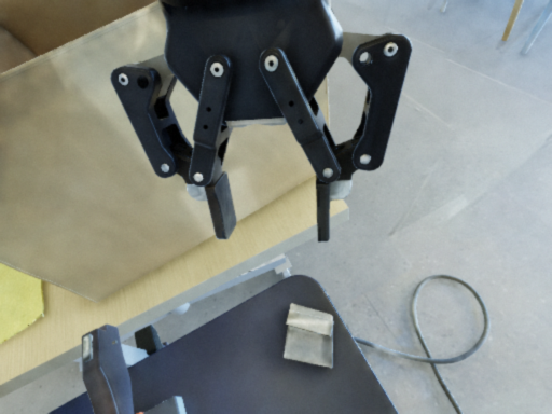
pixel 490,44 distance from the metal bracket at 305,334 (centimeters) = 187.1
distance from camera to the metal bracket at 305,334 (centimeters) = 26.3
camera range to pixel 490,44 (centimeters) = 156.1
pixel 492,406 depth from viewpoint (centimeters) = 83.3
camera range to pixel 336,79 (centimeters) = 165.6
